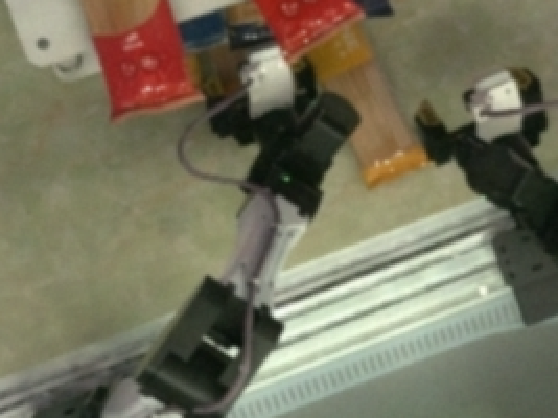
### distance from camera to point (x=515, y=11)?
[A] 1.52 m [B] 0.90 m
[A] 1.52 m

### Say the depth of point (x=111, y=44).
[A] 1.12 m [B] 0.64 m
[A] 1.12 m

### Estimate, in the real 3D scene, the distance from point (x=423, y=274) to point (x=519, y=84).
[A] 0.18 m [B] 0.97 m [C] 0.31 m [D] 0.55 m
[C] 0.31 m

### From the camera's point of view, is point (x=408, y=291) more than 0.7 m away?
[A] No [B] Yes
[B] Yes

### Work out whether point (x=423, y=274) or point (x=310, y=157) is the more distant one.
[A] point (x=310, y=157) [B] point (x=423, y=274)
[B] point (x=423, y=274)

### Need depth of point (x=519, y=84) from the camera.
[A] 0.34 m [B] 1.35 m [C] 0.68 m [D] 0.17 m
[B] 1.35 m

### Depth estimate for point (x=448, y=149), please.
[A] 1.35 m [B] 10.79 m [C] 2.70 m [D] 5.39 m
[A] 1.35 m

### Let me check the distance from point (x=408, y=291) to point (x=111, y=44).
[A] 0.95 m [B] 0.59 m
[B] 0.59 m

